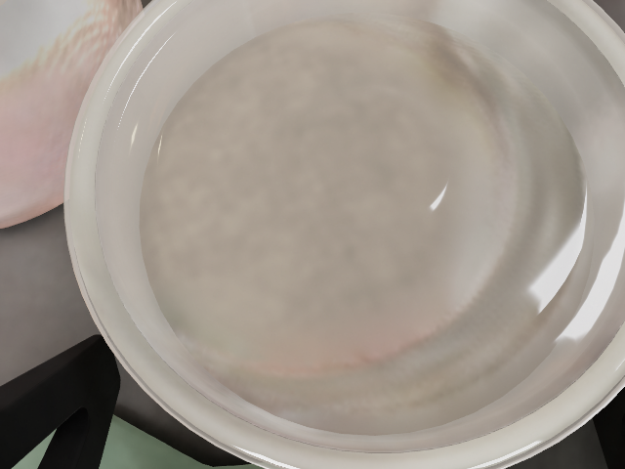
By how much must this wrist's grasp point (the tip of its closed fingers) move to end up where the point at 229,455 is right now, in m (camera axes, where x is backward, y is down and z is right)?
(-0.030, 0.033, -0.029)

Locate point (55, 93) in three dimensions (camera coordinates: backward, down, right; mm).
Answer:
(-125, -33, -61)

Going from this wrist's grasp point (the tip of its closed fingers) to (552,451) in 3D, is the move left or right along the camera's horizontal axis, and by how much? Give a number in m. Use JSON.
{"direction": "right", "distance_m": 0.055}

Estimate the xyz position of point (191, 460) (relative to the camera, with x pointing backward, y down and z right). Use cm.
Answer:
(-13.6, 5.8, -3.1)

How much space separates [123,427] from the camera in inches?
5.47

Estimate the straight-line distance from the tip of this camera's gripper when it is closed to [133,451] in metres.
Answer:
0.065

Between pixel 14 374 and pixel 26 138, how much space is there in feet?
0.222

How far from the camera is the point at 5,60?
0.106m

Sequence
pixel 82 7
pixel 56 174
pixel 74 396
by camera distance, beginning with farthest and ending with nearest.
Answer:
pixel 56 174 → pixel 82 7 → pixel 74 396

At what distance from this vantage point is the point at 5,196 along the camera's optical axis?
5.66 inches

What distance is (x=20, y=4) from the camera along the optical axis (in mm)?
101

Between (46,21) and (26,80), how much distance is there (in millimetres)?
14

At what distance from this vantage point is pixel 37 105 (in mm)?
123

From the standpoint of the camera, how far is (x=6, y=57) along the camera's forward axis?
106 mm

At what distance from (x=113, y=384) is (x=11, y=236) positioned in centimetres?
7.8

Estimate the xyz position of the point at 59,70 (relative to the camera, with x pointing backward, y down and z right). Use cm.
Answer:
(-12.2, -3.8, -5.8)

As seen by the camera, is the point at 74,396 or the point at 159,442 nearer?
the point at 74,396

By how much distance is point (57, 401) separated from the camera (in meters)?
0.089

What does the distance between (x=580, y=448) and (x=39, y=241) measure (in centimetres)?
16.5

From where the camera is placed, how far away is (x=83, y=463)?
0.099 m

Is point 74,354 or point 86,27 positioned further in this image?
point 86,27

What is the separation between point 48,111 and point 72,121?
11 millimetres

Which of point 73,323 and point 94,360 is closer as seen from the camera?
point 94,360

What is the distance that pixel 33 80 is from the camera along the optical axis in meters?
0.116

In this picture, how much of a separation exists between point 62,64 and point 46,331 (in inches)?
3.00

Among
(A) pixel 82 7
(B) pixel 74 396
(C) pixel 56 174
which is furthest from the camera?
(C) pixel 56 174

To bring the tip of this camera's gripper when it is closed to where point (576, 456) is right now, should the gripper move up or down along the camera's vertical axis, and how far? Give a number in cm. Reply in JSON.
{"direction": "down", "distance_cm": 3.2}
